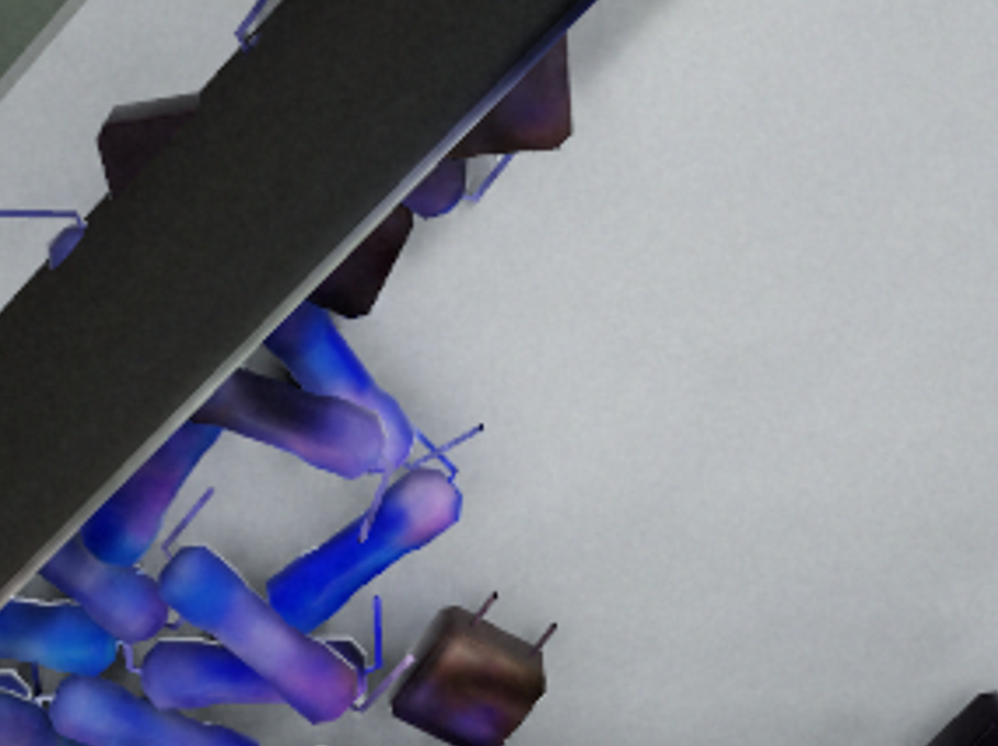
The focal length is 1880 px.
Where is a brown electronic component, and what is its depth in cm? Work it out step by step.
Pixel: (463, 677)
Endpoints: (417, 641), (538, 701)
Apparent size = √((538 − 417)² + (701 − 641)²) = 135 px
True size ≈ 1.1 cm
Distance = focal length × true size / apparent size = 1880 × 1.1 / 135 = 15.3 cm
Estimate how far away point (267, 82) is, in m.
0.11
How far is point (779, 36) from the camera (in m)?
0.13
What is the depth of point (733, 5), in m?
0.13
